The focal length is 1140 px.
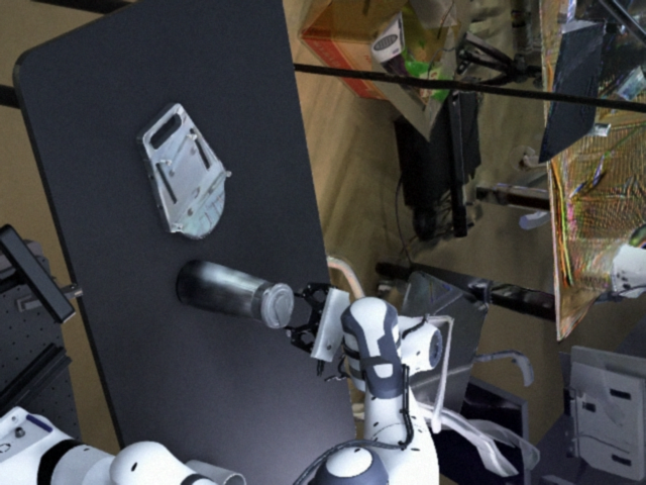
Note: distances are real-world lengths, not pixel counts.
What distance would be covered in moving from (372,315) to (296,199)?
2.118ft

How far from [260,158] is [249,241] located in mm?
181

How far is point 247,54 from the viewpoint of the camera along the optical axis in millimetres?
2342

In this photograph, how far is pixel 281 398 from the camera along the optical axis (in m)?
2.643

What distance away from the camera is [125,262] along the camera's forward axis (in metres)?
2.172

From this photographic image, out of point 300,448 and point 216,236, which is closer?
point 216,236

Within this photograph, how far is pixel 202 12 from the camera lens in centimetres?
221.7

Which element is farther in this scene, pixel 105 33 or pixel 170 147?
pixel 170 147

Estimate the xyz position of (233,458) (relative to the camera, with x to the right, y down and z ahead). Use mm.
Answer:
(-198, 479, 2542)

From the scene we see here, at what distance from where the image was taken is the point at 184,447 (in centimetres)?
240.2

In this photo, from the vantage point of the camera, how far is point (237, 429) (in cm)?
253.6

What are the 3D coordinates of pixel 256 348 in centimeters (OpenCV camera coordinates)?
(-14.7, 23.4, 253.8)

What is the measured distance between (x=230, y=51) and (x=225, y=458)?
887mm

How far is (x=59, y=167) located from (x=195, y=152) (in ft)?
1.056

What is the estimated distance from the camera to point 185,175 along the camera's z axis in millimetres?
2231

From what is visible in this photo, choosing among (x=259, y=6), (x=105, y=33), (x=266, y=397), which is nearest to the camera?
(x=105, y=33)

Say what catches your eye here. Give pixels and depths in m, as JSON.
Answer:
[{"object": "metal plate", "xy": [185, 171], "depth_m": 2.229}, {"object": "round lid", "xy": [277, 301], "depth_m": 2.173}, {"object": "silver container", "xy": [211, 294], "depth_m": 2.237}]

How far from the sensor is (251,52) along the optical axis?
7.713ft
